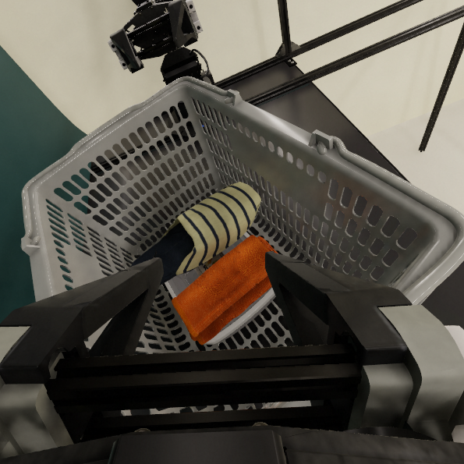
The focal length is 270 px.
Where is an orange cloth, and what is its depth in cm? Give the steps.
Location: (214, 291)
Edge pixels: (209, 266), (246, 309)
Apparent size = sqrt((246 - 209)**2 + (309 - 266)**2) = 57 px
Physical size ~ 7.8 cm
Depth = focal length * physical size / apparent size = 270 * 7.8 / 57 = 36.9 cm
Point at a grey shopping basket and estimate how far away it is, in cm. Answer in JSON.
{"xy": [448, 236], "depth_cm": 19.1}
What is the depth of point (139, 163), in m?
0.795
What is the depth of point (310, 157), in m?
0.284
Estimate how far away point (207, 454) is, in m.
0.041
